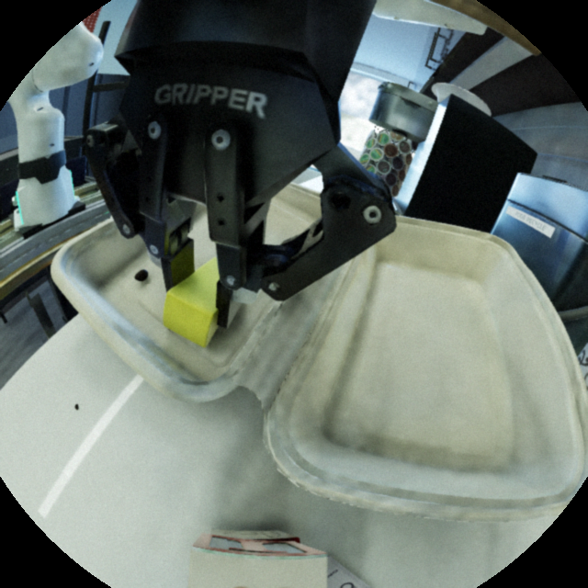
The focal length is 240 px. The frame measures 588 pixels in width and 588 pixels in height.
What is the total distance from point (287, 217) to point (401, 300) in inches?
5.26

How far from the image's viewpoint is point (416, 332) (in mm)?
145

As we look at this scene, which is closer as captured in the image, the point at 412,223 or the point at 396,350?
the point at 396,350

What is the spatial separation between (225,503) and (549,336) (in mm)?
194

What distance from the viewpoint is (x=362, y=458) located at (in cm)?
8.0

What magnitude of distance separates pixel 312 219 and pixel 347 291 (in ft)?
0.44

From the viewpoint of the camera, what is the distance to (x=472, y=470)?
0.07m

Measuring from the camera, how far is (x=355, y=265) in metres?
0.15

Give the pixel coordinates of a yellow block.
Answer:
(190, 322)

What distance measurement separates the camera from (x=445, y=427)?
0.294ft

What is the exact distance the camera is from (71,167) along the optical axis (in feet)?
1.33

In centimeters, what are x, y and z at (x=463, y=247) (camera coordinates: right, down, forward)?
(16.5, -4.5, 18.9)

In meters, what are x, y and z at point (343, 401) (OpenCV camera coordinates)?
(0.026, 0.056, 0.114)

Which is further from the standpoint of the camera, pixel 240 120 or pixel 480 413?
pixel 480 413

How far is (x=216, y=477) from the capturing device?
82 millimetres

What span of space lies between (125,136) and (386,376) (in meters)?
0.17

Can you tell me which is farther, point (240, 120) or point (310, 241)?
point (310, 241)

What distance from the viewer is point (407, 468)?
74 millimetres
